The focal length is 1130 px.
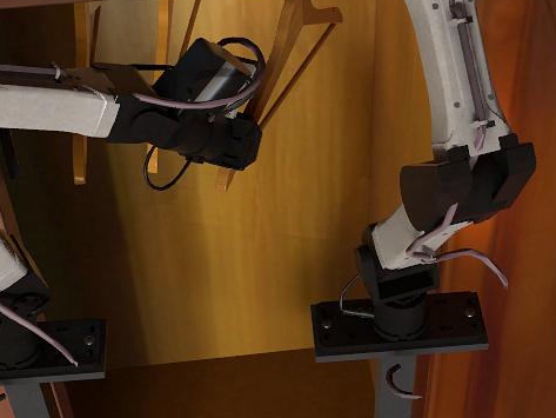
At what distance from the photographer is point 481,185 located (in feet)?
3.36

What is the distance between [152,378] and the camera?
2.55 metres

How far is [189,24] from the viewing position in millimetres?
1710

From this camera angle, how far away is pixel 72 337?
53.77 inches

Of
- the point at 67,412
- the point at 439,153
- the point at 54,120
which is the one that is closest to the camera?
the point at 439,153

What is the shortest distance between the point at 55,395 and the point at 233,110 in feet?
2.15

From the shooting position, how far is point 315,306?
1.40 meters

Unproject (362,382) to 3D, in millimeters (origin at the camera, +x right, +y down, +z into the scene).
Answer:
(190, 387, 2519)

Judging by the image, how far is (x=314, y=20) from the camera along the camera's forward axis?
5.023 feet

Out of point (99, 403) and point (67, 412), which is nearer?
point (67, 412)

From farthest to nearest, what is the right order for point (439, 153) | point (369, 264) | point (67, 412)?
point (67, 412), point (369, 264), point (439, 153)

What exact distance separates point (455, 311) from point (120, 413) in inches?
50.78

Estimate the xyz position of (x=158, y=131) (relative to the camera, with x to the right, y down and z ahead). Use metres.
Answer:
(-0.127, -0.082, 1.199)

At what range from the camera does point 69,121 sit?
1146 millimetres

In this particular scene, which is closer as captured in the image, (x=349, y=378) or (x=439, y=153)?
(x=439, y=153)

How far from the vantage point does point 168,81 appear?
122.8 centimetres

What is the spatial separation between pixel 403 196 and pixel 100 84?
0.33m

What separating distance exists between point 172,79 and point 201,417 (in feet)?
4.53

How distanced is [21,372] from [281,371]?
1.26 meters

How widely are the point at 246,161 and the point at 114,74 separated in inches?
8.34

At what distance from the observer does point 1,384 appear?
1346 millimetres

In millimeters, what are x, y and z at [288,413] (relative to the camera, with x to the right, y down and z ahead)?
(23, 448, 2470)
